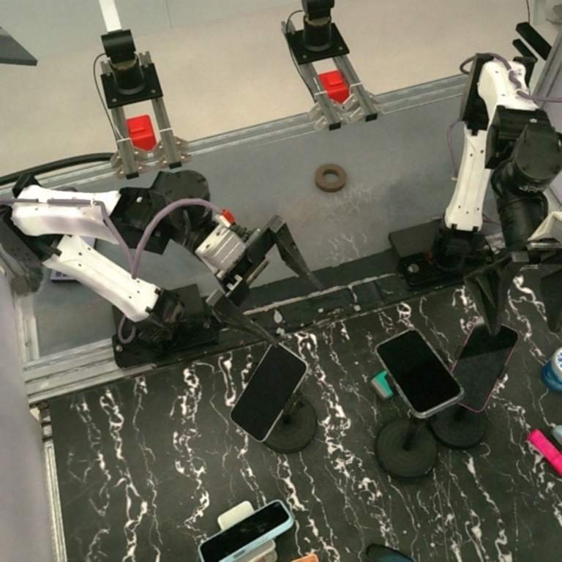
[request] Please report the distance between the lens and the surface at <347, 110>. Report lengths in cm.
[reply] 156 cm
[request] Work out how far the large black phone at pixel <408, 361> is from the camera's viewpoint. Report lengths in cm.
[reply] 90 cm
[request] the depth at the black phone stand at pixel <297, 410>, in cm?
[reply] 100 cm
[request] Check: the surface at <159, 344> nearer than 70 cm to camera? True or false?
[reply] False
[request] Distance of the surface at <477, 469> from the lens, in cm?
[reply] 110 cm
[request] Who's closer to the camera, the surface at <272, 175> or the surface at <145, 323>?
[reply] The surface at <145, 323>
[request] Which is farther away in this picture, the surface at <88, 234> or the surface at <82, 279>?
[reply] The surface at <82, 279>
